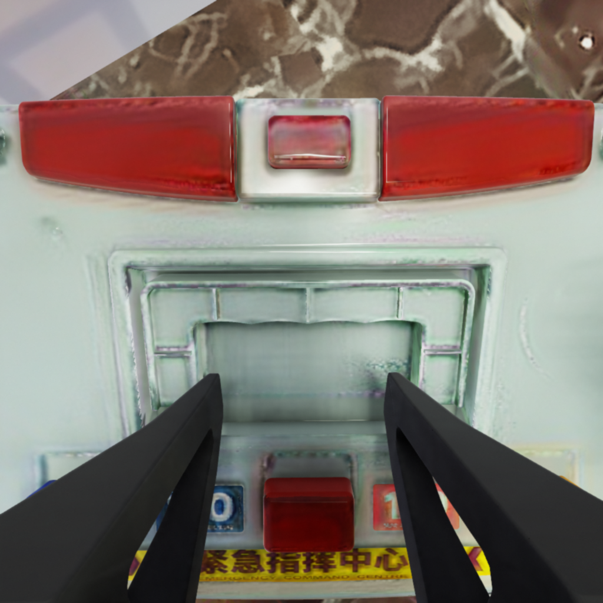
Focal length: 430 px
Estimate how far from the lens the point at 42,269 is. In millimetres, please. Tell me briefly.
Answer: Somewhere near 123 mm.
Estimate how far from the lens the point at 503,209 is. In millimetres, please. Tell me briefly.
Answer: Somewhere near 121 mm.
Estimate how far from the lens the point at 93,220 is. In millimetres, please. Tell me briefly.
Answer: Somewhere near 120 mm.
